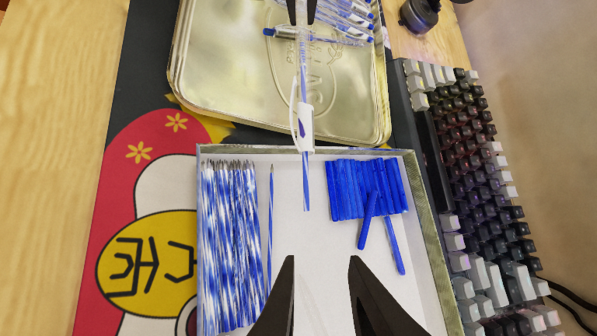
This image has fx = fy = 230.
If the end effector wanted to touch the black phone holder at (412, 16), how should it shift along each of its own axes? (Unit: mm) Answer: right: 159mm, up: 123mm and forward: 334mm
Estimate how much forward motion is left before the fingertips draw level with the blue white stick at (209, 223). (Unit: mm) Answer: 53mm
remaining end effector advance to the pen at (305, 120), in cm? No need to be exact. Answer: 6cm
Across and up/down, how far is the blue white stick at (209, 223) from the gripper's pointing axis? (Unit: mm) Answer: left: 72mm and down: 24mm
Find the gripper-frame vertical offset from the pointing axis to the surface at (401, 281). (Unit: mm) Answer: down: 115mm
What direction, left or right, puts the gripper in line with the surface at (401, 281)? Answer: right
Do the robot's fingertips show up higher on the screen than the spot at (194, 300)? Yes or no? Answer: yes
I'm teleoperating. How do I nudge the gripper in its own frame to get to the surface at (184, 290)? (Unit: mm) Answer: left: 85mm, down: 59mm and forward: 27mm
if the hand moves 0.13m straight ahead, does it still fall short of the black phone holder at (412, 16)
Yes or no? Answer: yes
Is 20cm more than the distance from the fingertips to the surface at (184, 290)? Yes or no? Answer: yes
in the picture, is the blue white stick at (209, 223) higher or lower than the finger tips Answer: higher
